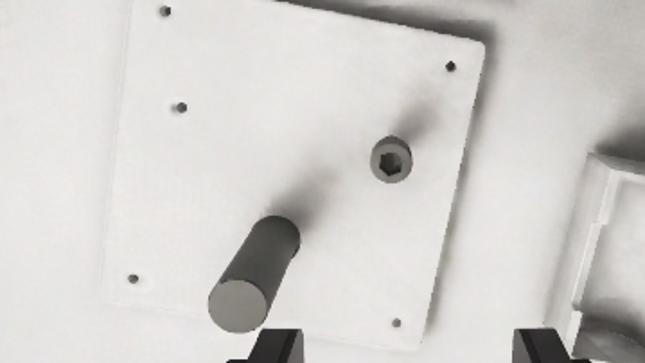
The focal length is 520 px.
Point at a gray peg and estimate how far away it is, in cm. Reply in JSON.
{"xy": [252, 299], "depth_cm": 13.2}
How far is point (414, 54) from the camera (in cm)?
16.4
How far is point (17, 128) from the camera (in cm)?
17.4
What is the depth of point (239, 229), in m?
0.17
